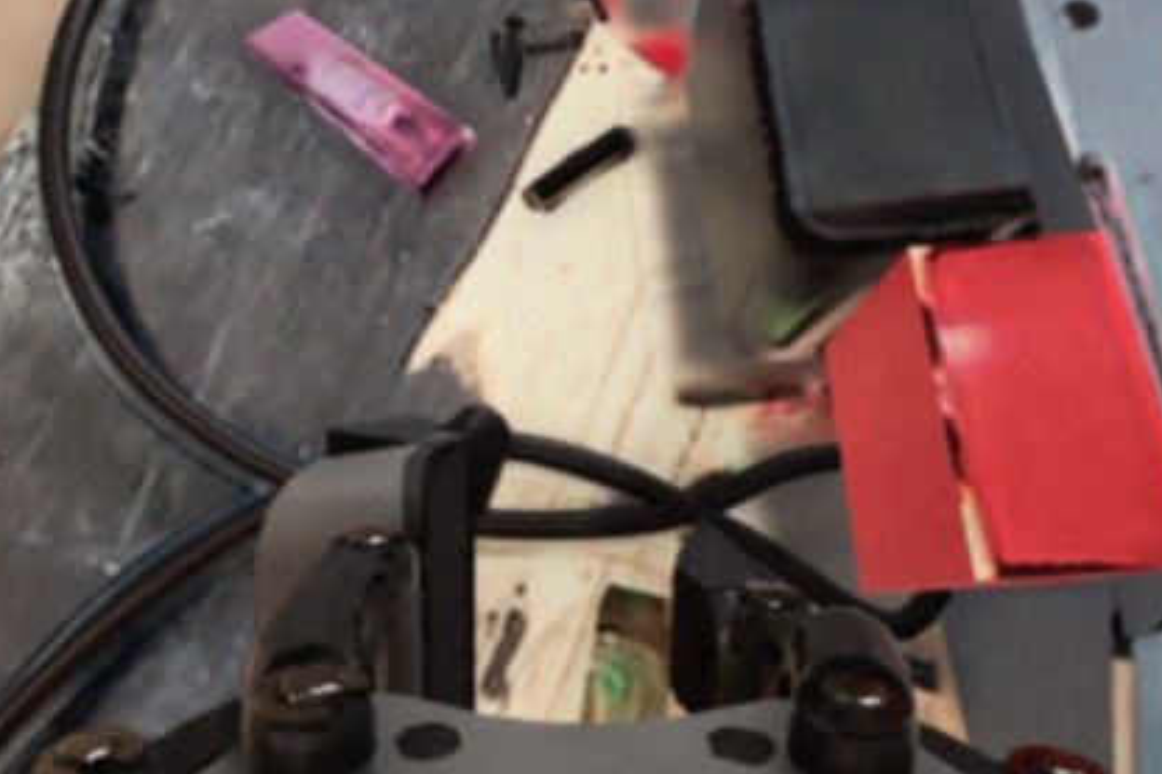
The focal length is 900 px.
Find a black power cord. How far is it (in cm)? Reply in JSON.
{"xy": [54, 101], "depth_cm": 22.0}
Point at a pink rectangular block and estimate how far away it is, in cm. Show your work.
Position in the image: (392, 132)
Edges: (276, 22), (456, 172)
Span in the image = √((456 - 276)² + (172 - 22)²) = 234 px
Actual span ≈ 6.4 cm
Distance from the camera = focal length · actual span / span in the image = 900 · 6.4 / 234 = 24.6 cm
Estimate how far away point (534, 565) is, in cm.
20.8
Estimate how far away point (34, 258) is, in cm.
23.0
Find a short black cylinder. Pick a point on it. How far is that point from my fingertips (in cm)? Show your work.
Where the fingertips would meet: pixel (583, 569), depth ≈ 15.9 cm
Short black cylinder: pixel (593, 155), depth ≈ 23.2 cm
Ahead = object depth - fingertip depth = 23.2 - 15.9 = 7.3 cm
Right of the fingertips ≈ 0.4 cm
Down from the fingertips ≈ -9.1 cm
Total distance = √(ahead² + right² + down²) = √(7.3² + 0.4² + (-9.1)²) = 11.7 cm
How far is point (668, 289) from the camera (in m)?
0.228
